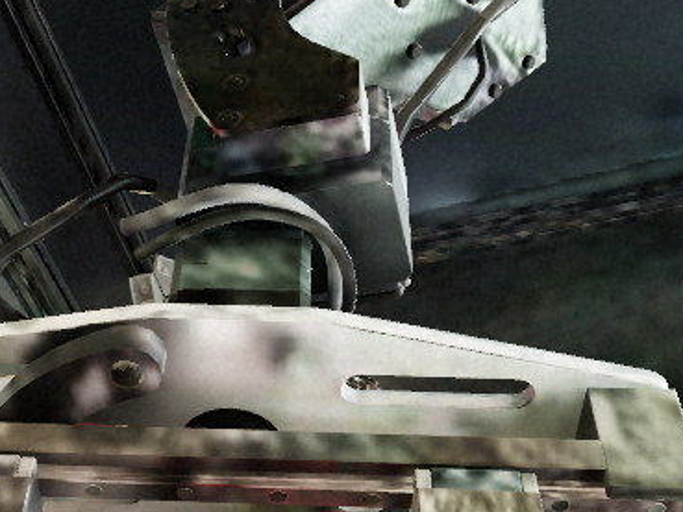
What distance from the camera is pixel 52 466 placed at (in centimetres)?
18.6

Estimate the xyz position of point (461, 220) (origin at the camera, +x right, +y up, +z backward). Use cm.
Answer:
(9.0, 2.6, -88.4)

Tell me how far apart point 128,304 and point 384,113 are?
65.9 centimetres

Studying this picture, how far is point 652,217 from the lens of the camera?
33.89 inches

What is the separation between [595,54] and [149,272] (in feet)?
1.197

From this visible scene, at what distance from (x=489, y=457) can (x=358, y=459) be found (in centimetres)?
2.1

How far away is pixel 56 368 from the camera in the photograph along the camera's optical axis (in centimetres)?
18.4

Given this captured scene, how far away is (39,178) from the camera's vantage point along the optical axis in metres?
0.757

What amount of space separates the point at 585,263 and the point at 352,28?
593 mm

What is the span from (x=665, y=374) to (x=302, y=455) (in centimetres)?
61.5

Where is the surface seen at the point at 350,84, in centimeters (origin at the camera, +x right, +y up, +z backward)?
(0.2, 3.5, -23.6)

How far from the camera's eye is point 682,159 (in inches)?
34.75

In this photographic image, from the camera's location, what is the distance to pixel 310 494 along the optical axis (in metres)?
0.186

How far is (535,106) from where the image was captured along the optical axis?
83.9 centimetres

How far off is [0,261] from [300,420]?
7.6cm

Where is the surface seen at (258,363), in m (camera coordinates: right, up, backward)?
(-0.014, -0.018, -0.197)

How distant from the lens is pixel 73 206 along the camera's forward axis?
9.72 inches

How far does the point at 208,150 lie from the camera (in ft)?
0.828
